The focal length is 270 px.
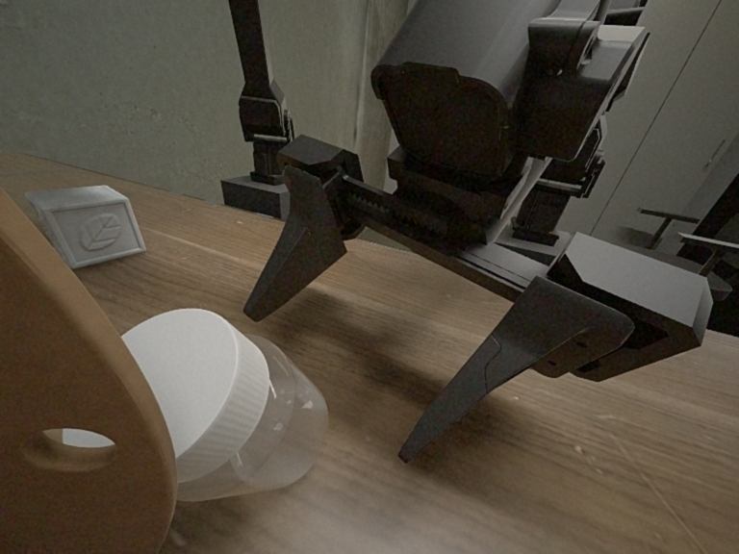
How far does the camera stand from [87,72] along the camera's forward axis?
622 millimetres

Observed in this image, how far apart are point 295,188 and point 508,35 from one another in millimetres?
103

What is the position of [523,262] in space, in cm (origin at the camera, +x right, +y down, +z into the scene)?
(6.7, -0.6, 11.7)

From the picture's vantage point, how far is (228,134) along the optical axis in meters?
1.002

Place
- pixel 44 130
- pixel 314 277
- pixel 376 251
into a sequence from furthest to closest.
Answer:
1. pixel 44 130
2. pixel 376 251
3. pixel 314 277

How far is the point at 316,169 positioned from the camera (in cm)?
13.9

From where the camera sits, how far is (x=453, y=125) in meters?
0.093

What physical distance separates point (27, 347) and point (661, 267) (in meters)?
0.131

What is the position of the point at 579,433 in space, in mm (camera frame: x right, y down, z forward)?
(113, 84, 145)

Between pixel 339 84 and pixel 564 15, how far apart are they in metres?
1.864

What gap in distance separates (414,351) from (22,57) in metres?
0.939

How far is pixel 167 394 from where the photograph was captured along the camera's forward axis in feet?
0.185

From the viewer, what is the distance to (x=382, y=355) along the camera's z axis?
178 millimetres

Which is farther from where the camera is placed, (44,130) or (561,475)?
(44,130)

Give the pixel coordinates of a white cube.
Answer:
(73, 234)

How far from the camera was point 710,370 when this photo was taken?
19.8 centimetres

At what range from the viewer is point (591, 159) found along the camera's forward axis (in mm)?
321

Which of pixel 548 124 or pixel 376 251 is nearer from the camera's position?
pixel 548 124
